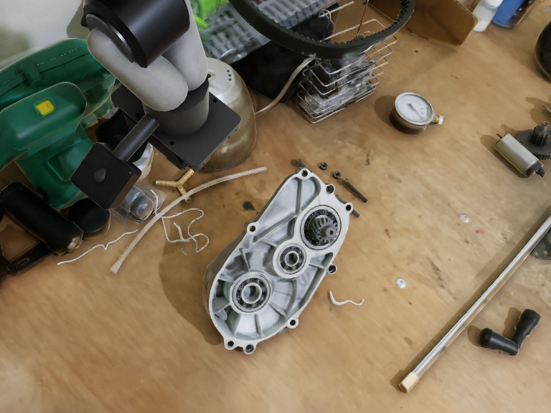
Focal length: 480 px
Question: What's the range from the camera to the long metal rod at column 445, row 342? I need it in millimetres.
Answer: 532

Question: How far is the black spark plug cap at column 518, row 338 from where the picture was taken? I need it in millimetres.
Answer: 546

Question: Find the depth of the spot at column 148, row 192. I need it in millimetres.
Answer: 585

